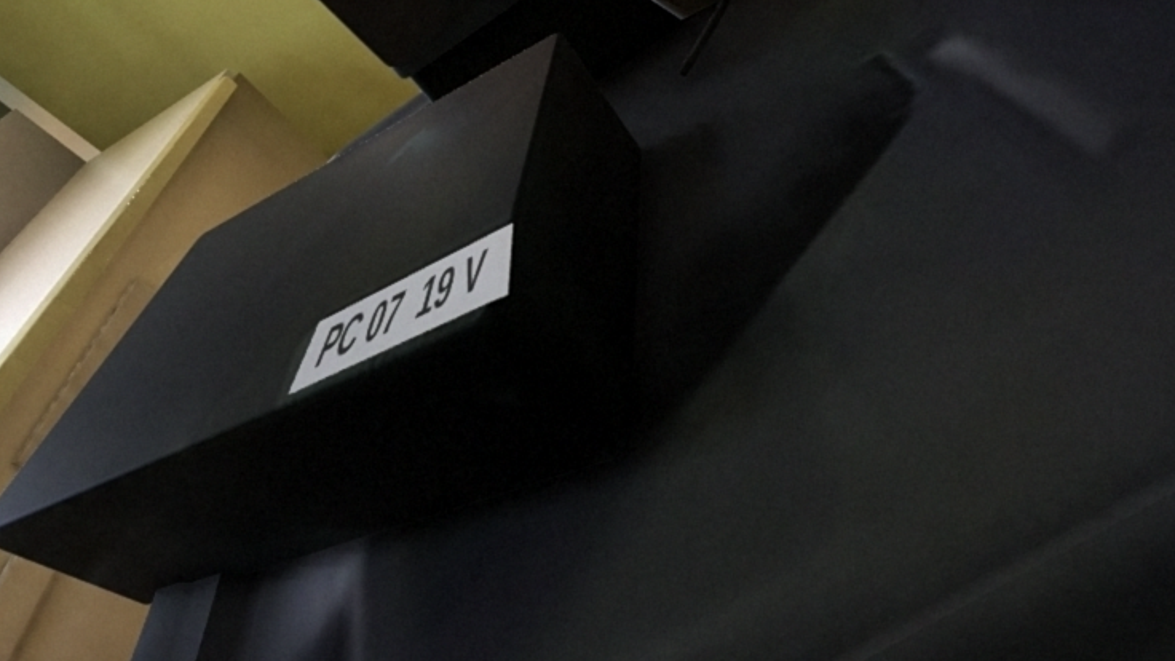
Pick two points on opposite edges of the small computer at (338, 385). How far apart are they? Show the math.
True size ≈ 22.7 cm
Edges: (30, 561), (640, 214)
Apparent size = sqrt((640 - 30)^2 + (561 - 214)^2) = 702 px
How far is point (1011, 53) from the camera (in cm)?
22.0
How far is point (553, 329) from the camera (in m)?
0.17
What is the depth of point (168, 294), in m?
0.29
